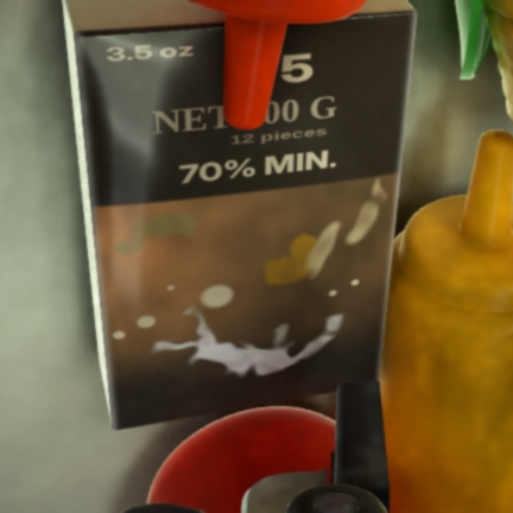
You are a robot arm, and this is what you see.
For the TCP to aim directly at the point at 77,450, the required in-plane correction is 7.9 cm to the left and 2.0 cm down.
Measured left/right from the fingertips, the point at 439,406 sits 0.8 cm to the left.
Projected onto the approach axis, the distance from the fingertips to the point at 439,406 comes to 1.7 cm.
